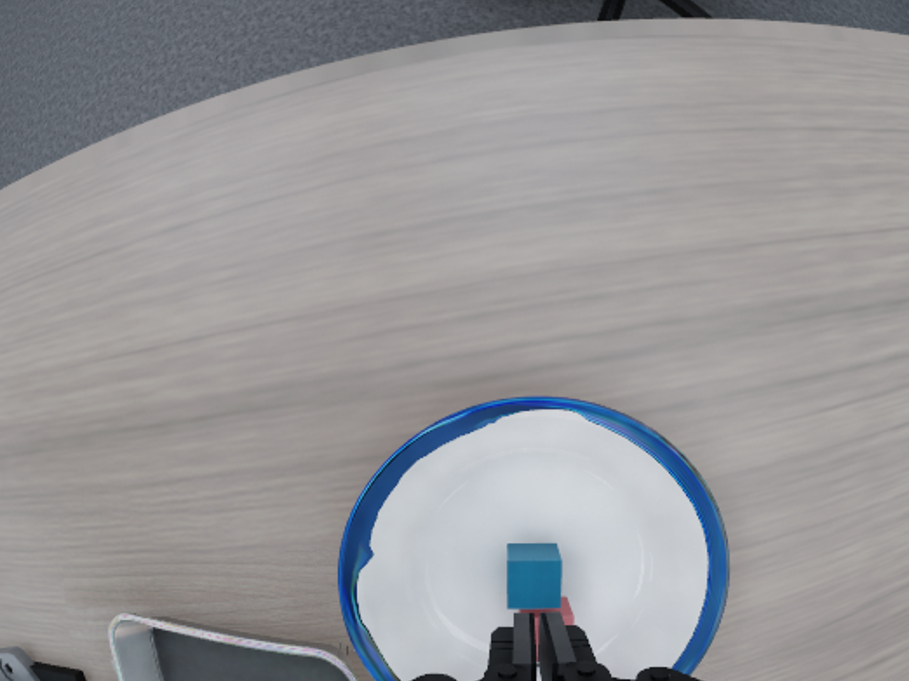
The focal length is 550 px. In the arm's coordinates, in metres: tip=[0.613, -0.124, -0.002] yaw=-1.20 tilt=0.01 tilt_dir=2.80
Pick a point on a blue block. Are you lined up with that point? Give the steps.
Blue block: at (545, 579)
Spot straight below the gripper: (532, 608)
Gap right in the image ≈ 0.005 m
Gap up in the image ≈ 0.012 m
Image right, in the arm's axes = (cos(yaw), sin(yaw)) = (cos(-1.20), sin(-1.20)) = (0.362, -0.932)
Image up, in the arm's axes = (-sin(yaw), cos(yaw)) = (0.932, 0.362)
Move = gap right × image right + gap up × image up = 0.005 × (0.362, -0.932) + 0.012 × (0.932, 0.362) = (0.013, 0.000) m
Target = tip + move = (0.613, -0.124) + (0.013, 0.000) = (0.626, -0.124) m
Distance to move = √(0.013² + 0.000²) = 0.013 m
Lined up (within 0.02 m)? 0.013 < 0.02, so yes
